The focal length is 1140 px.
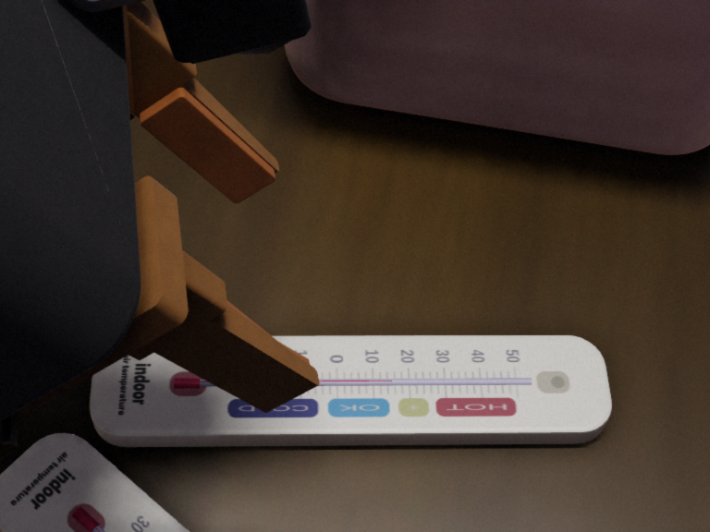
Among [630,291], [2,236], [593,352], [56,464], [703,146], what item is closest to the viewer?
[2,236]

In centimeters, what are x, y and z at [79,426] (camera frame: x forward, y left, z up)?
(31.5, 7.6, -4.4)

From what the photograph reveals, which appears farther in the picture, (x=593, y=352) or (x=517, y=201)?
(x=517, y=201)

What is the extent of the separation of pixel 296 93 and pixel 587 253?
0.110m

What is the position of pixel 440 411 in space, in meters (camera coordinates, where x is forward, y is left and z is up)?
(0.313, -0.023, -0.040)

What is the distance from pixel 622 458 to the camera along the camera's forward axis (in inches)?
12.50

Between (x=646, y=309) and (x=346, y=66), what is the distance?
0.119m

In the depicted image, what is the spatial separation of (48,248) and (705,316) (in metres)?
0.248

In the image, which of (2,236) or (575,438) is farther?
(575,438)

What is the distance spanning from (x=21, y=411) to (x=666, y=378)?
0.208m

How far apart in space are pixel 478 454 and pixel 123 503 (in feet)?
0.317

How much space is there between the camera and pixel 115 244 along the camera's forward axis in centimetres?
15.6

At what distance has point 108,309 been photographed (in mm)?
151

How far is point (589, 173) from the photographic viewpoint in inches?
14.61

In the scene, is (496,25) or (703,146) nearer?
(496,25)

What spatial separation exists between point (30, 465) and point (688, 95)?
217 mm

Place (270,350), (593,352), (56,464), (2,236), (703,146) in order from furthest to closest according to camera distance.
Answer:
1. (703,146)
2. (593,352)
3. (56,464)
4. (270,350)
5. (2,236)

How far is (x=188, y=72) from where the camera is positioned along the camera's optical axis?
0.244 meters

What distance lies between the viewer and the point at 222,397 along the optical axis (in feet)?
1.024

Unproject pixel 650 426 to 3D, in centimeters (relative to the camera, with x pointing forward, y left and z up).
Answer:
(32.3, -8.3, -4.5)

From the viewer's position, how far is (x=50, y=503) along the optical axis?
294 mm

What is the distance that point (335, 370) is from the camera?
1.044 ft

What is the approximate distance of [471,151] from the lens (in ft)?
1.226
